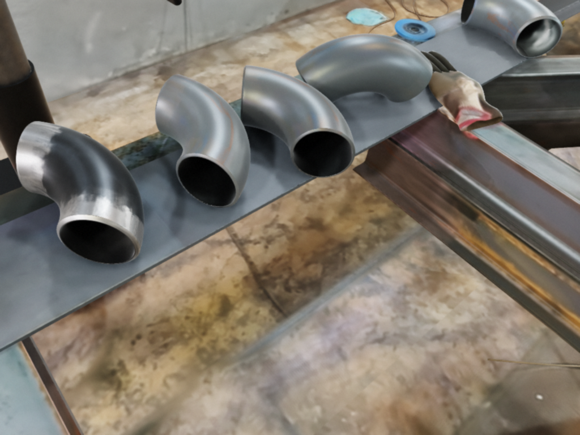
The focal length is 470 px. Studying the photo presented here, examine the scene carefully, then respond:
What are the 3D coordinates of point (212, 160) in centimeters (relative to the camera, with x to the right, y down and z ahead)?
(-11.5, -8.5, 69.2)

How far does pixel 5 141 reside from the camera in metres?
1.453

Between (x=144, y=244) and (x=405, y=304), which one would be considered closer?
(x=144, y=244)

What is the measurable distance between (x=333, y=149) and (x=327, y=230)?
1.496 metres

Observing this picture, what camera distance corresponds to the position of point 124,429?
166.2 centimetres

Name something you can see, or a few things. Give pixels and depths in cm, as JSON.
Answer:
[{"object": "blue disc", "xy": [402, 29], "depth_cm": 122.4}, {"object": "work glove", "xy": [445, 85], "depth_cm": 102.2}, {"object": "grey pipe elbow", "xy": [182, 115], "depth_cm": 77.6}]

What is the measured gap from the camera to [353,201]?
98.04 inches

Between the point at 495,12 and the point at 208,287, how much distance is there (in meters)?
1.498

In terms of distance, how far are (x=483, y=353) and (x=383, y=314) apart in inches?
17.42

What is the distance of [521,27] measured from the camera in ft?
3.707

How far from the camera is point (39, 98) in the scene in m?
1.409

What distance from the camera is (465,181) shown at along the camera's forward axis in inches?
42.44

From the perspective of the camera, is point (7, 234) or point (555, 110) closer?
point (7, 234)

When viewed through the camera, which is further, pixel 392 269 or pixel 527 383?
pixel 392 269

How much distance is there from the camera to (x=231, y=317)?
1984 millimetres

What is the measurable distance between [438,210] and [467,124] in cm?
30.8

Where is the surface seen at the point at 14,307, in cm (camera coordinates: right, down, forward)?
(-36.9, 12.0, 62.8)

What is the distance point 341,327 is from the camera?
78.73 inches
